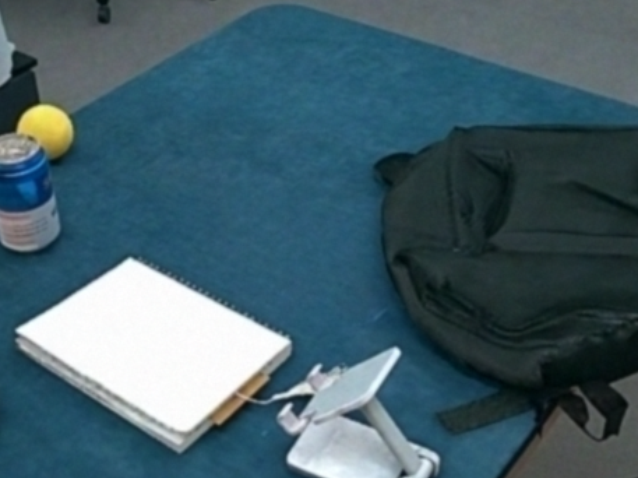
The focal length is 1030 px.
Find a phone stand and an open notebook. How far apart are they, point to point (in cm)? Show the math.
Phone stand: pixel (383, 447), depth ≈ 84.3 cm
Open notebook: pixel (152, 382), depth ≈ 89.5 cm
Gap in the image plane ≈ 20.0 cm
Depth gap = 89.5 − 84.3 = 5.2 cm
Straight-line distance = √(gap in the image plane² + depth gap²) = √(20.0² + 5.2²) = 20.7 cm
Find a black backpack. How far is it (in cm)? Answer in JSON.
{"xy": [605, 241], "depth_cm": 103.2}
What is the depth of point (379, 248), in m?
1.071
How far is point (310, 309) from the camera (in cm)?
99.6
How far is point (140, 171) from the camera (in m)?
1.198
